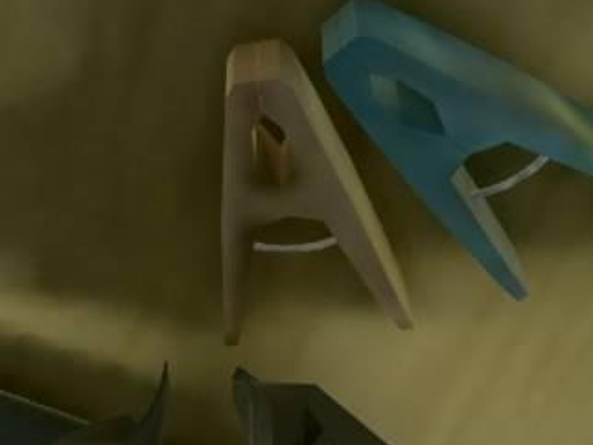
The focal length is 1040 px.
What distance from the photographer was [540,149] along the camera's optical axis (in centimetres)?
13.7

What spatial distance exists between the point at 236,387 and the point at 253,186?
3.2 cm

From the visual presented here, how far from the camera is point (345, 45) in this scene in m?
0.13

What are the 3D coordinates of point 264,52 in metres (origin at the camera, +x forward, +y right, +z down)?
(0.133, -0.004, -0.022)

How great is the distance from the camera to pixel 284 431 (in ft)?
0.45

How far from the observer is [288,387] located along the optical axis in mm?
144

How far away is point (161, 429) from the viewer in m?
0.14

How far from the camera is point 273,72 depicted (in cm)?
13.0

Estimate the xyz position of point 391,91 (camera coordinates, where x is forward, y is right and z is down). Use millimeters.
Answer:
(137, 12, -17)

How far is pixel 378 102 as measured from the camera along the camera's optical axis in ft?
0.43

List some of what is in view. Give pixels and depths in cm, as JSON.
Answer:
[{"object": "beige clothespin", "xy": [317, 182], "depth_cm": 14.2}, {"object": "blue clothespin", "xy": [472, 103], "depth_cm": 13.2}]

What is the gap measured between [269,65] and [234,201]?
0.072ft

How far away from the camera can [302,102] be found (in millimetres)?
133
